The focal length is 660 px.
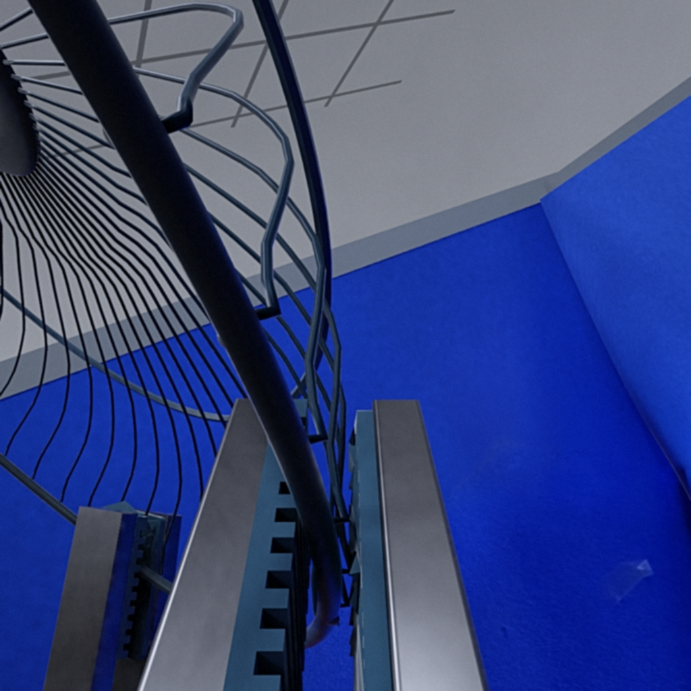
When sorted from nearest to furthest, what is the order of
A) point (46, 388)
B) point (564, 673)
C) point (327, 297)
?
1. point (327, 297)
2. point (46, 388)
3. point (564, 673)

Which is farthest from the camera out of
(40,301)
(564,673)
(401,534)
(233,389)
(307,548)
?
(564,673)

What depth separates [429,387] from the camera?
469 millimetres

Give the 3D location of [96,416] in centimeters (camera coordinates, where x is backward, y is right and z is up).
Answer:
(-37.9, -14.4, -4.1)

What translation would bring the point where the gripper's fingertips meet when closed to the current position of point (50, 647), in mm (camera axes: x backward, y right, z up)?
(-255, -152, -140)

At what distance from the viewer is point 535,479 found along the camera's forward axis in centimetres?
48.5

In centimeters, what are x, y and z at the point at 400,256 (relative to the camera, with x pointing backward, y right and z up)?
(-48.8, 4.1, 6.7)

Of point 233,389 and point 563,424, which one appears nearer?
point 233,389

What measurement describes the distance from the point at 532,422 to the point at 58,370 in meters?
0.332

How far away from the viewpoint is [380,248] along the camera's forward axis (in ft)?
1.581

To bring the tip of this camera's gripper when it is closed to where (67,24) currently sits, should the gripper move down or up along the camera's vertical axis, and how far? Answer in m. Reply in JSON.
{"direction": "up", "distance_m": 0.033}

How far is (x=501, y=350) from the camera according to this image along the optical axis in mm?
502

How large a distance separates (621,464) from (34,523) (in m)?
0.421

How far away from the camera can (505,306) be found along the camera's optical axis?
51.5 centimetres

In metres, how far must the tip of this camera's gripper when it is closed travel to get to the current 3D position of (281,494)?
0.019

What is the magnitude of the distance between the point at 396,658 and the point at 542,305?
50.7 cm

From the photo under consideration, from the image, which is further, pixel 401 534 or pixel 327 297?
pixel 327 297

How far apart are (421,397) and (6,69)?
0.367 metres

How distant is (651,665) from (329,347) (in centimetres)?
33.4

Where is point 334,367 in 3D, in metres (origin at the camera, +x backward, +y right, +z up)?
(-0.078, -0.001, -0.003)

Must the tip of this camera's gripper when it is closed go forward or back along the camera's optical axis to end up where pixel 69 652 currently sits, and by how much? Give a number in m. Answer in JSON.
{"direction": "forward", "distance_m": 0.105}

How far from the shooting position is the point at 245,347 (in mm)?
44

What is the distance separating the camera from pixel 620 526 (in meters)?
0.504

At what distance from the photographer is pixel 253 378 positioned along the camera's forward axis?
4.6 cm

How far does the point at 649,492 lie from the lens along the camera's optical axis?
524 mm

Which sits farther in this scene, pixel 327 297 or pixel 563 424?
pixel 563 424
